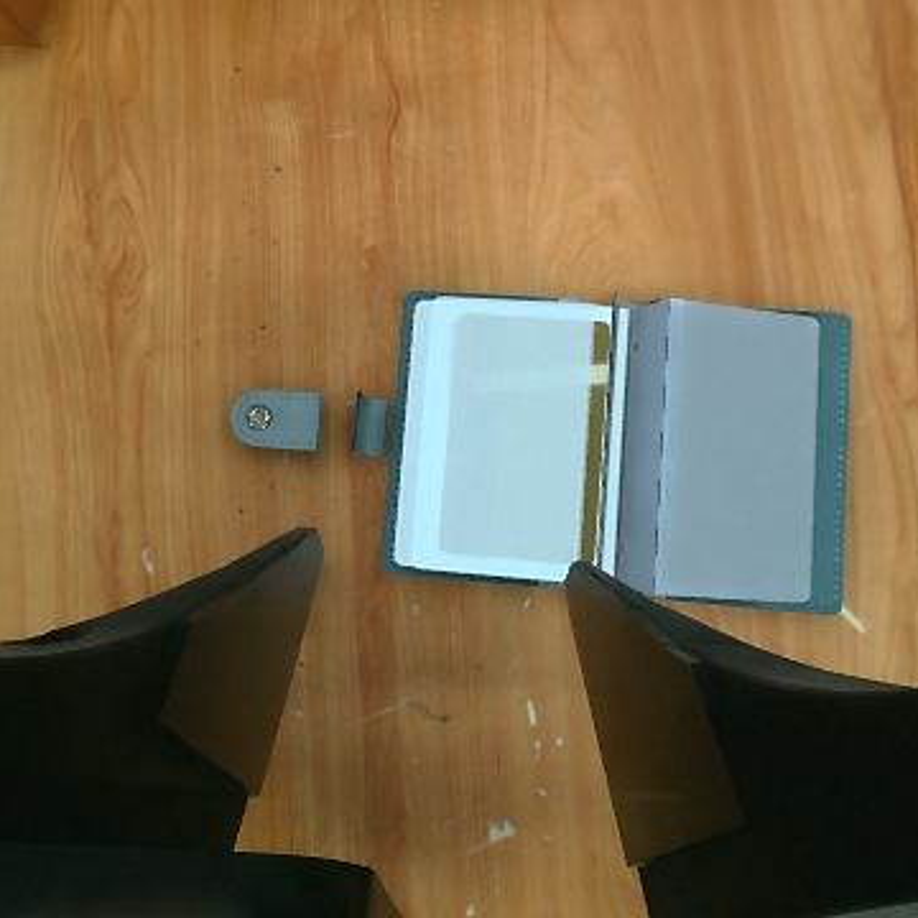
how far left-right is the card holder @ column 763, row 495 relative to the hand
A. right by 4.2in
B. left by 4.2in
A
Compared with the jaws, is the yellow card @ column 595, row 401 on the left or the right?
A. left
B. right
B
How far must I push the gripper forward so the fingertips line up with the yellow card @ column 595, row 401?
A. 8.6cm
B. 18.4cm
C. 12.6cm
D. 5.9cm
D
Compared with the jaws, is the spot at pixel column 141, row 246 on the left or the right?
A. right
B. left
B
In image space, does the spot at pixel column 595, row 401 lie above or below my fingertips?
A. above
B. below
A
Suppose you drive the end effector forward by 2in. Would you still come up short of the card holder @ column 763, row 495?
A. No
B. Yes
A
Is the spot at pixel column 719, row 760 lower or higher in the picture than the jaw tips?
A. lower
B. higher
A
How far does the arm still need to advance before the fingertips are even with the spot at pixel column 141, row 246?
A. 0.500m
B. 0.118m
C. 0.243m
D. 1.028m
B
